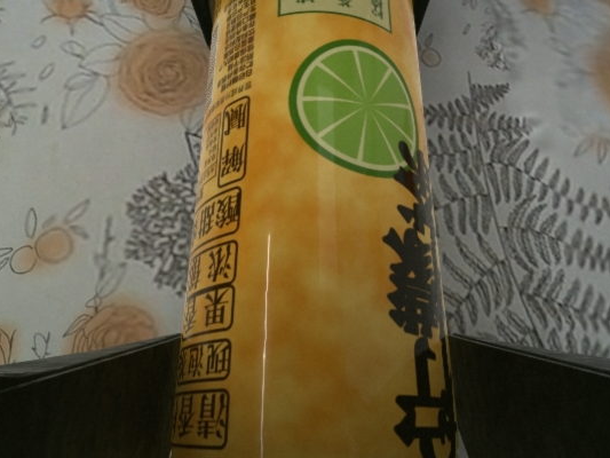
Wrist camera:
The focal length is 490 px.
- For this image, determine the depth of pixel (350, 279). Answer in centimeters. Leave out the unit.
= 9.2
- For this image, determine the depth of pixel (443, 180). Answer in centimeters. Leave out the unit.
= 18.5
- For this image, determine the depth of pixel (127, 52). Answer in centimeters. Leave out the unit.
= 20.0
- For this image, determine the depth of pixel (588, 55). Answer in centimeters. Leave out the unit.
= 20.7
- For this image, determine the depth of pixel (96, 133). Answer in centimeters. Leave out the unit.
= 18.7
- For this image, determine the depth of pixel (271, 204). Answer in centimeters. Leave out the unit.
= 9.9
